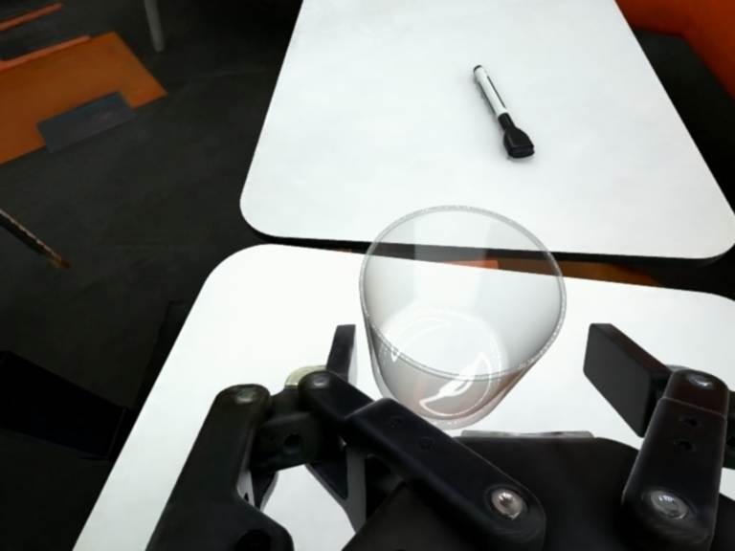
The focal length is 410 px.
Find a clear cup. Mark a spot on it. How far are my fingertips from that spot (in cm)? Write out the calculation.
Where the fingertips would meet: pixel (462, 332), depth ≈ 16.8 cm
Clear cup: pixel (498, 281), depth ≈ 21.1 cm
Forward = object depth - fingertip depth = 21.1 - 16.8 = 4.3 cm
Right of the fingertips ≈ 2.8 cm
Down from the fingertips ≈ -2.0 cm
Total distance = √(forward² + right² + down²) = √(4.3² + 2.8² + (-2.0)²) = 5.5 cm
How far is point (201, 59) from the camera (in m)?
1.618
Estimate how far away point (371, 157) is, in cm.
33.6
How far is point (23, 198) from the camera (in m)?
1.230
